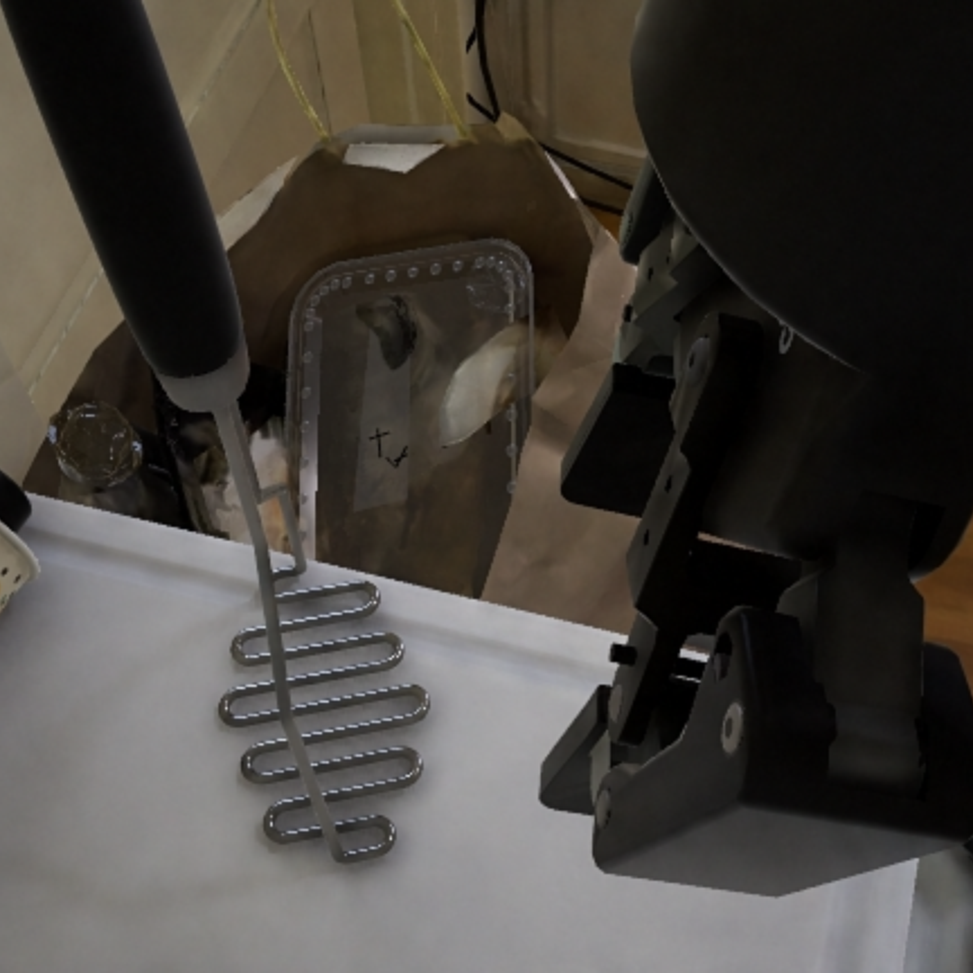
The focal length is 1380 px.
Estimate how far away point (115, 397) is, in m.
0.778
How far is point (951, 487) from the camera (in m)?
0.148
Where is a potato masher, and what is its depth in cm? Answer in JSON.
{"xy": [102, 70], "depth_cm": 23.4}
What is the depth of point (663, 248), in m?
0.207
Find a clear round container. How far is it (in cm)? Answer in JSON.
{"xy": [91, 435], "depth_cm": 68.9}
